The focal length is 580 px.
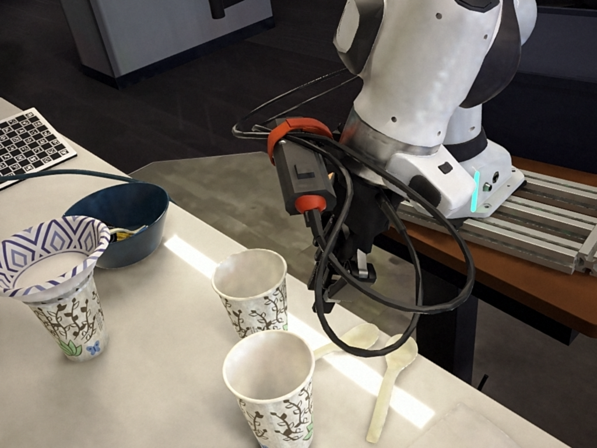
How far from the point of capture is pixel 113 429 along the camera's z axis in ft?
2.141

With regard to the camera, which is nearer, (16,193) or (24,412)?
(24,412)

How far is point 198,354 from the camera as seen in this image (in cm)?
72.8

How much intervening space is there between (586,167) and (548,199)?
0.143 metres

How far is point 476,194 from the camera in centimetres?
100.0

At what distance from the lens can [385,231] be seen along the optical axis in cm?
112.5

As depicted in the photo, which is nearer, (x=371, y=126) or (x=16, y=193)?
(x=371, y=126)

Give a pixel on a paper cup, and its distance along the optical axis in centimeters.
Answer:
(236, 283), 71.3 centimeters

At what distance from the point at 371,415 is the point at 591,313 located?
1.422 ft

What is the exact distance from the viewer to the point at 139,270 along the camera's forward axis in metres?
0.887

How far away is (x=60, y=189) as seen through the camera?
113.3 centimetres

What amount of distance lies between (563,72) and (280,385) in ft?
2.830

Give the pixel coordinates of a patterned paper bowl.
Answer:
(56, 249)

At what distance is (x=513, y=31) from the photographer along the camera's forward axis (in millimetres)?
548

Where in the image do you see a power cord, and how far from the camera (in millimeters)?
(111, 175), 1044 millimeters

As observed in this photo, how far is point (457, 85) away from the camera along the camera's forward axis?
46.3cm

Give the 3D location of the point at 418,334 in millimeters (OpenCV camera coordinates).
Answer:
(277, 256, 1333)

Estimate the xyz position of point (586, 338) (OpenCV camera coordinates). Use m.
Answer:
(0.870, 0.345, 1.742)

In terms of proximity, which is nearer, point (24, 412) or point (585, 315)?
point (24, 412)

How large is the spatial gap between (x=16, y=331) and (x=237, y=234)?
1.625m
